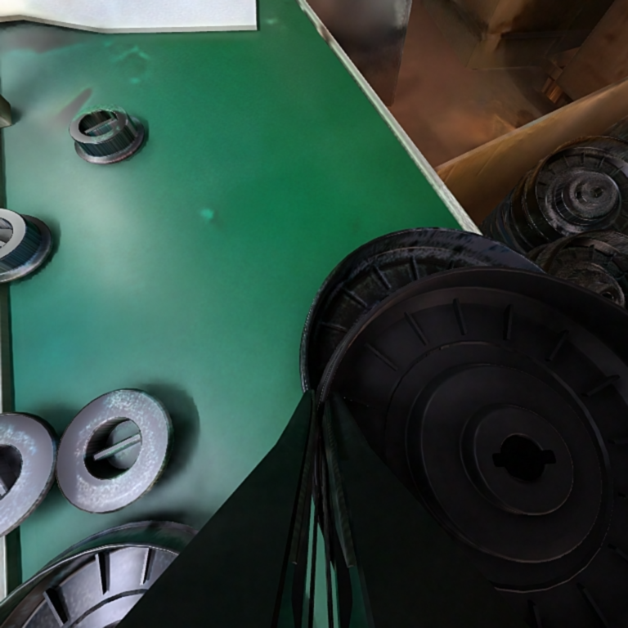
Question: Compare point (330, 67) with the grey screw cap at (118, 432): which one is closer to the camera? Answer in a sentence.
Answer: The nearer one is the grey screw cap at (118, 432).

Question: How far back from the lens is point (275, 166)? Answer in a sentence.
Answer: The camera is 8.4 inches from point (275, 166).

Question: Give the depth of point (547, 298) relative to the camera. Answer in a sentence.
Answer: I'd say 4.2 inches.

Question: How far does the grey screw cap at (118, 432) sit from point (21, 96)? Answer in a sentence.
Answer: I'd say 13.4 inches.

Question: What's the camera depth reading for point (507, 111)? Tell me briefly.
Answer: 50.4 inches.

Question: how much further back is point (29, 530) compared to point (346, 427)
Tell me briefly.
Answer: by 2.6 inches

